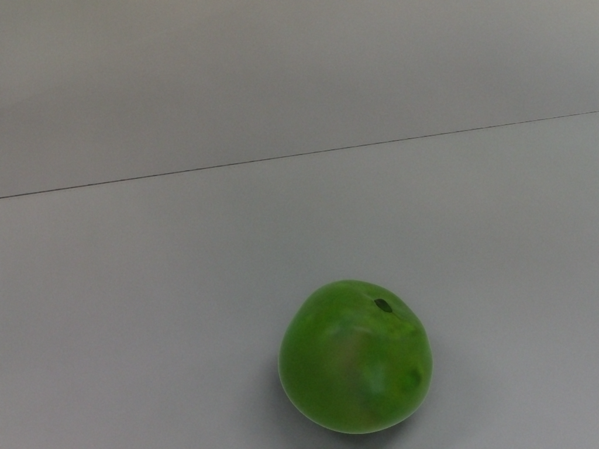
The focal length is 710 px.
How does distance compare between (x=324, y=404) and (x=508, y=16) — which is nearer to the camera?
(x=324, y=404)

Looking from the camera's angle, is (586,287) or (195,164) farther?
(195,164)

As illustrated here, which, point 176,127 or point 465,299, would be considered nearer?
point 465,299

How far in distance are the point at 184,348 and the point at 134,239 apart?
104mm

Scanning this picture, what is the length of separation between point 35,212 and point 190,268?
13.4 cm

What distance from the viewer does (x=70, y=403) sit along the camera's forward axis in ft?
1.375

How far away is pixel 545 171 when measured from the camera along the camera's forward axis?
55.8cm

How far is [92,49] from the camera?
688 mm

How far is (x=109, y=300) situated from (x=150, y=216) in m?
0.080

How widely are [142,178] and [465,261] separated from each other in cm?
25.3

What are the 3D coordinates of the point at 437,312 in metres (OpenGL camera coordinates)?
(0.090, -0.057, -0.463)

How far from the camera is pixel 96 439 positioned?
40.3 centimetres

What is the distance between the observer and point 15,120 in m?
0.610

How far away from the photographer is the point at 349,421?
367 millimetres

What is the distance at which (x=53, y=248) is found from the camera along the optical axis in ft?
1.660

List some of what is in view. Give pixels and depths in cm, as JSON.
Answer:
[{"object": "green fruit", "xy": [373, 352], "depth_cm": 35.6}]

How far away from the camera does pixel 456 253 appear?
499mm

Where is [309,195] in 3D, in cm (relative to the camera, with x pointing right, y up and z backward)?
(0.7, 2.2, -54.2)
